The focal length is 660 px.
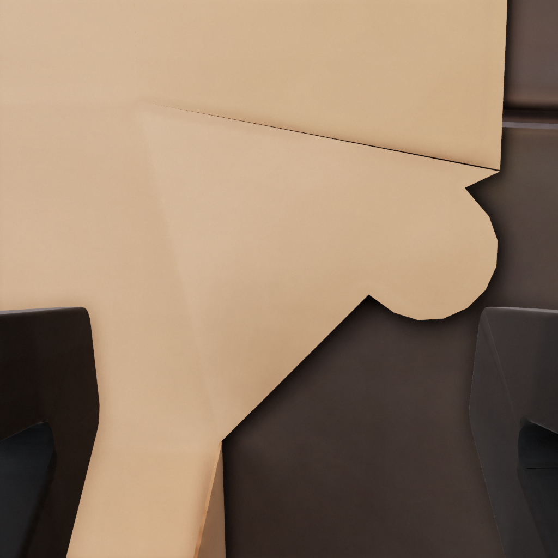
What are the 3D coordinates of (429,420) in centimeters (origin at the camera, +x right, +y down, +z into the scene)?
(2.3, 2.1, 9.8)

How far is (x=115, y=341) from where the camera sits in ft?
0.312

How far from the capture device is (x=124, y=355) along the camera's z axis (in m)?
0.095

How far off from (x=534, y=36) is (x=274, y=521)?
80 millimetres

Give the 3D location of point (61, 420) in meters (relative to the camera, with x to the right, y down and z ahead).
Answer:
(-0.021, 0.014, 0.063)

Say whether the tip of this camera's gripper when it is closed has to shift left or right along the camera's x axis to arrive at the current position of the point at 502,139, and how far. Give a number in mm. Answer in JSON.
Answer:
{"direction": "right", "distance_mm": 31}

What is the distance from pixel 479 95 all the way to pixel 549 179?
1.6cm

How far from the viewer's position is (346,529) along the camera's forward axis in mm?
101

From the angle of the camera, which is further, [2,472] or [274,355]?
[274,355]

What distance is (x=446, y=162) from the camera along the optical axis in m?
0.088

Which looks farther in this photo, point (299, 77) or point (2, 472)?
point (299, 77)

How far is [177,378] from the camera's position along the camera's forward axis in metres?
0.096

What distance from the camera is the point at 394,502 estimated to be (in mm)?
101

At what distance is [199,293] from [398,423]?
3.6 cm

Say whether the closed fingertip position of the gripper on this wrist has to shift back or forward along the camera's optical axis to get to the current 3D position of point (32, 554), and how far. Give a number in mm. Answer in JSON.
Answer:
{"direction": "back", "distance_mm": 19}

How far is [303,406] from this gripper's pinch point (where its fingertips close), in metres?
0.026

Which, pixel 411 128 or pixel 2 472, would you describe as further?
pixel 411 128

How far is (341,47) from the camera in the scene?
0.290ft

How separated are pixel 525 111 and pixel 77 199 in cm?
6.5

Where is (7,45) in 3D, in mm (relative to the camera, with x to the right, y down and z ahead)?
(-37, -32, 89)

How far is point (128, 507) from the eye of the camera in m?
0.099

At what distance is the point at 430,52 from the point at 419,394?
4.9cm

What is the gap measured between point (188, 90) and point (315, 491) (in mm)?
62

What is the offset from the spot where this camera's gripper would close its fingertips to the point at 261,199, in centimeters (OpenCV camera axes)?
(-0.3, -2.1, 1.6)

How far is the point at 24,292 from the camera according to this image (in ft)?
0.309
